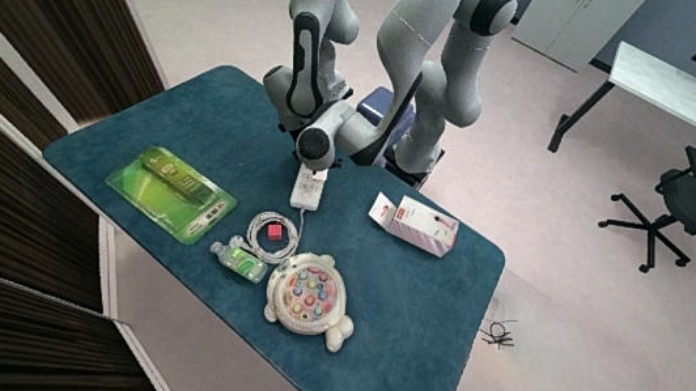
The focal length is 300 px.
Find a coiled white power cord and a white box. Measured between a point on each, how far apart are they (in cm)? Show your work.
Coiled white power cord: at (255, 247), depth ≈ 87.9 cm
White box: at (427, 234), depth ≈ 93.8 cm
Difference across the image ≈ 51.9 cm
Depth difference = 93.8 − 87.9 = 5.9 cm
Distance = √(difference across the image² + depth difference²) = √(51.9² + 5.9²) = 52.2 cm
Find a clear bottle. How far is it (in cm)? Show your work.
Location: (237, 264)
Opposite edges: (217, 247), (264, 275)
Span in pixels = √((264 − 217)² + (275 − 247)²) = 55 px
Actual span ≈ 15.2 cm
Distance = focal length × actual span ÷ span in pixels = 300 × 15.2 ÷ 55 = 82.9 cm
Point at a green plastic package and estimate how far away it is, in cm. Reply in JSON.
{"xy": [179, 215], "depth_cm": 87.2}
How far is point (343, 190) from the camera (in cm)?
107.5
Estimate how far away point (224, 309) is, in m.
0.794
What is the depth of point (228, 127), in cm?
112.8
